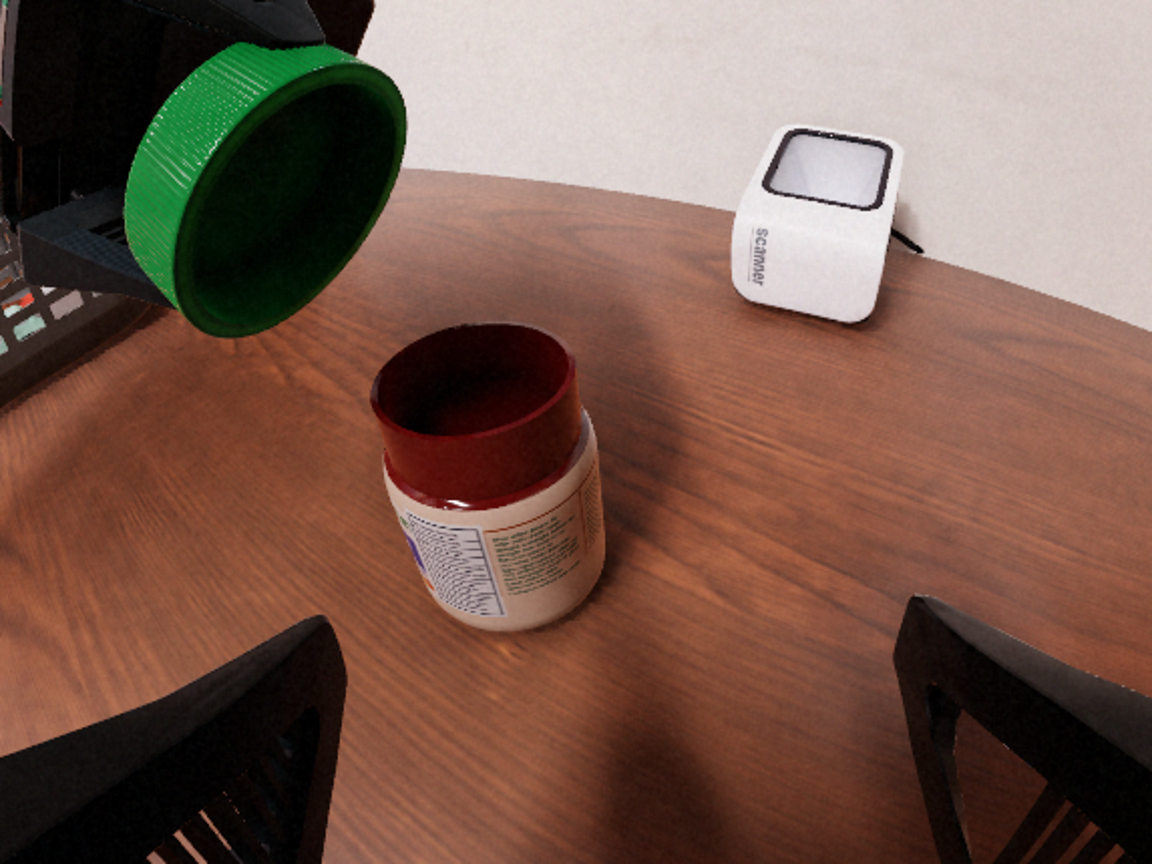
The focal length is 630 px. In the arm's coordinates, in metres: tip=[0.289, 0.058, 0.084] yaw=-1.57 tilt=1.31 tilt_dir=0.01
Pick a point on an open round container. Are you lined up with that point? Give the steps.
Open round container: pixel (519, 469)
Spot straight below the gripper: (629, 814)
Gap right in the image ≈ -0.024 m
Gap up in the image ≈ 0.068 m
Image right, in the arm's axes = (cos(yaw), sin(yaw)) = (cos(-1.57), sin(-1.57)) = (0.001, -1.000)
Image up, in the arm's axes = (-sin(yaw), cos(yaw)) = (1.000, 0.001)
Move = gap right × image right + gap up × image up = -0.024 × (0.001, -1.000) + 0.068 × (1.000, 0.001) = (0.068, 0.024) m
Goal = tip + move = (0.289, 0.058) + (0.068, 0.024) = (0.357, 0.082) m
Distance to move = √(0.068² + 0.024²) = 0.072 m
Lined up (within 0.02 m)? 0.072 ≥ 0.02, so no
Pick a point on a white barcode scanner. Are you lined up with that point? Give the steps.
White barcode scanner: pixel (805, 211)
Spot straight below the gripper: (629, 814)
Gap right in the image ≈ 0.111 m
Gap up in the image ≈ 0.275 m
Image right, in the arm's axes = (cos(yaw), sin(yaw)) = (cos(-1.57), sin(-1.57)) = (0.001, -1.000)
Image up, in the arm's axes = (-sin(yaw), cos(yaw)) = (1.000, 0.001)
Move = gap right × image right + gap up × image up = 0.111 × (0.001, -1.000) + 0.275 × (1.000, 0.001) = (0.275, -0.111) m
Goal = tip + move = (0.289, 0.058) + (0.275, -0.111) = (0.564, -0.053) m
Distance to move = √(0.275² + (-0.111)²) = 0.297 m
Lined up (within 0.02 m)? 0.297 ≥ 0.02, so no
